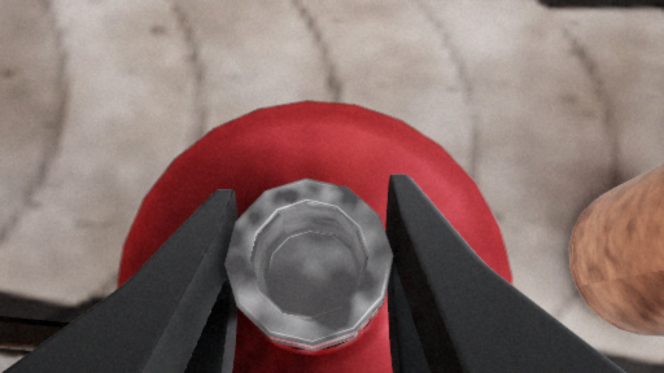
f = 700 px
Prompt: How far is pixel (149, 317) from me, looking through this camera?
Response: ~72 mm

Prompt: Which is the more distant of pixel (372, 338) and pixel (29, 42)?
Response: pixel (29, 42)

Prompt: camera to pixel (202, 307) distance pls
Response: ~87 mm

